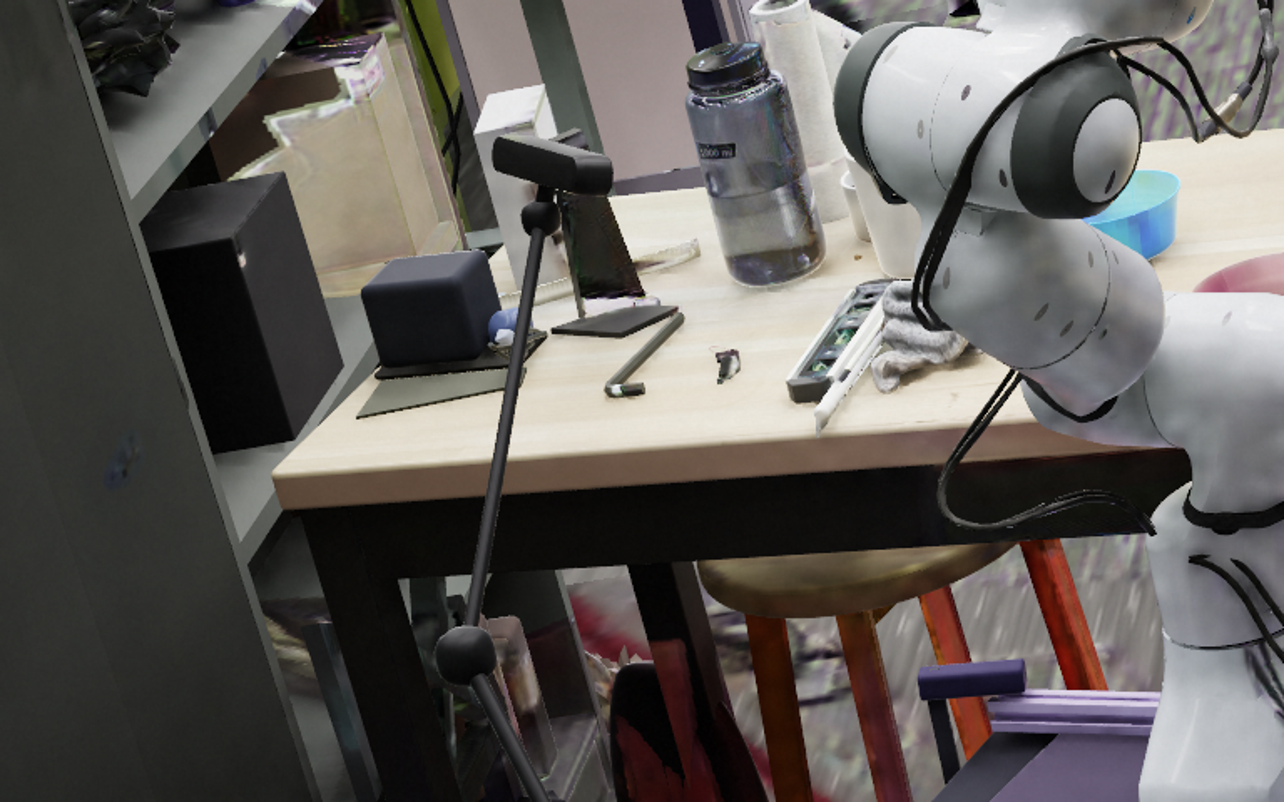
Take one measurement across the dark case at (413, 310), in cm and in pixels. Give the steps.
True size ≈ 12.0 cm
Opposite edges: (366, 316), (499, 302)
Apparent size = √((499 - 366)² + (316 - 302)²) = 134 px
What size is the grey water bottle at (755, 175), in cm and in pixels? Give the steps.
True size ≈ 18.4 cm
Opposite edges: (733, 86), (783, 283)
Apparent size = √((783 - 733)² + (283 - 86)²) = 203 px
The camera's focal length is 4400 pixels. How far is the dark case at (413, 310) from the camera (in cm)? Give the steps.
Depth = focal length × true size / apparent size = 4400 × 12.0 / 134 = 394.0 cm
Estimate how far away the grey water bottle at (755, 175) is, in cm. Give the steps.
Depth = focal length × true size / apparent size = 4400 × 18.4 / 203 = 398.8 cm
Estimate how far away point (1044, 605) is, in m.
4.186
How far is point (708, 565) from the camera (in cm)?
416.1
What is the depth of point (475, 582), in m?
3.198
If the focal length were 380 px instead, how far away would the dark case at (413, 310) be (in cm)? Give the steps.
Depth = focal length × true size / apparent size = 380 × 12.0 / 134 = 34.0 cm
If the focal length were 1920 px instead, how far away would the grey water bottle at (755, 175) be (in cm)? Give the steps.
Depth = focal length × true size / apparent size = 1920 × 18.4 / 203 = 174.0 cm
